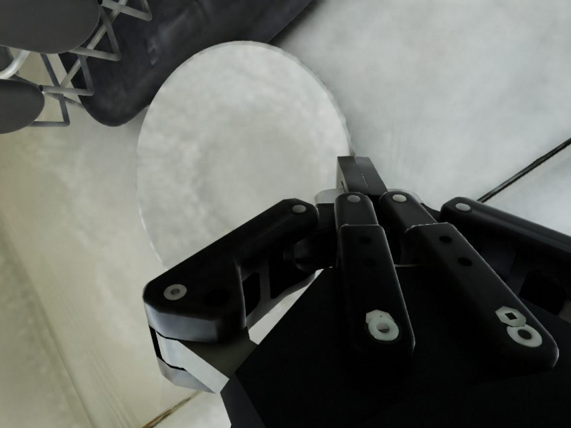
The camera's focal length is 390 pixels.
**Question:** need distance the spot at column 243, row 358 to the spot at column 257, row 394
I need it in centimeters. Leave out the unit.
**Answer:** 1.5

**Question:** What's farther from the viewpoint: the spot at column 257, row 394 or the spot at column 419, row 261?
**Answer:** spot at column 419, row 261

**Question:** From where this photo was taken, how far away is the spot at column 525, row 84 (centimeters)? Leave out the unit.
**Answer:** 17.3

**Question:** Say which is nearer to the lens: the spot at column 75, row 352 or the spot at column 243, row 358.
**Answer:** spot at column 243, row 358

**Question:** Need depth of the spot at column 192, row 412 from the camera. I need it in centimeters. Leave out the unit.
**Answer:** 26.7

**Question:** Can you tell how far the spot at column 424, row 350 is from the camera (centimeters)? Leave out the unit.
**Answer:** 7.5

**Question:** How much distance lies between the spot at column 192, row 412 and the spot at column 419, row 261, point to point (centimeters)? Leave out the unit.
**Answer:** 22.8

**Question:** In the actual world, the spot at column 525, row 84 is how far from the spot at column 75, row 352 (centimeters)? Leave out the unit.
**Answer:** 39.5

